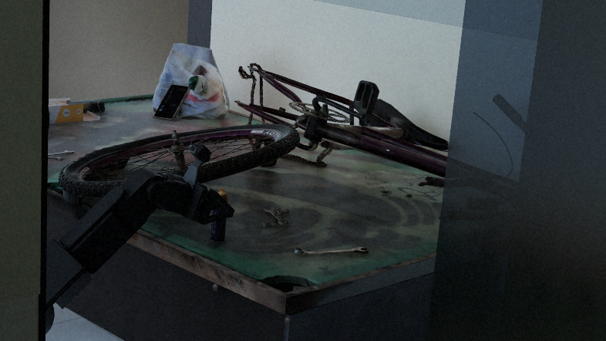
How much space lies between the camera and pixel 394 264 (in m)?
2.52

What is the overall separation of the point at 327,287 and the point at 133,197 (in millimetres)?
553

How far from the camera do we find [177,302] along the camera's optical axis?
100.50 inches

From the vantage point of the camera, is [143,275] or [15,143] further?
[143,275]

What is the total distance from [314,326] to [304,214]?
572mm

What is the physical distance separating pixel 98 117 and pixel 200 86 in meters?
0.36

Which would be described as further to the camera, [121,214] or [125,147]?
[125,147]

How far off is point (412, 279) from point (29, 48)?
168.1cm

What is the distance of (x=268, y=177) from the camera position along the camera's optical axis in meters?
3.21

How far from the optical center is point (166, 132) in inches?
144.48

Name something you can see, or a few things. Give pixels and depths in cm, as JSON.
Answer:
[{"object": "plastic bag", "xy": [200, 107], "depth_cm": 387.3}, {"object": "yellow-white cardboard box", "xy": [70, 113], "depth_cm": 369.3}, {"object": "black tire", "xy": [78, 175], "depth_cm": 287.5}]

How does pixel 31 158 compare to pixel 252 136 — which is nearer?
pixel 31 158

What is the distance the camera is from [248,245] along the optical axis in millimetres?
2584

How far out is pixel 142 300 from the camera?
2656 millimetres

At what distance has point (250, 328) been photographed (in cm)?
237.3

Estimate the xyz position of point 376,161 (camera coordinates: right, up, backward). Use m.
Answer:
(0.235, 0.028, -3.486)

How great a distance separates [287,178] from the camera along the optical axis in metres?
3.20

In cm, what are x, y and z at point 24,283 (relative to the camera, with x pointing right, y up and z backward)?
(-26.5, -10.7, -103.7)
